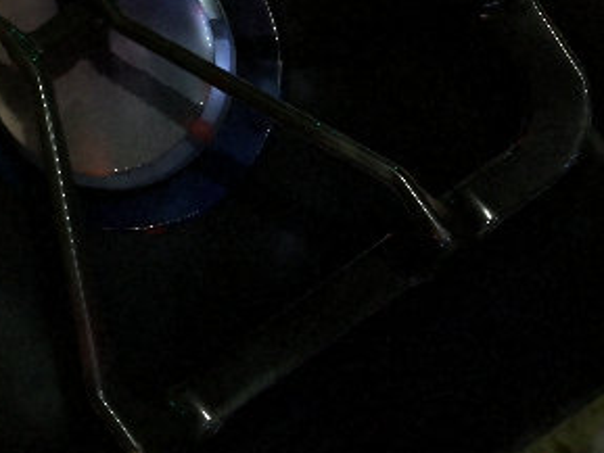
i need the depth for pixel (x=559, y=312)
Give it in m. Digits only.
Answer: 0.307
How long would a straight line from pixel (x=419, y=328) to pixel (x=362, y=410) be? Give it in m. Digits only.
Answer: 0.032
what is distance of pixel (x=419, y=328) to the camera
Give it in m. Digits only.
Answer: 0.313
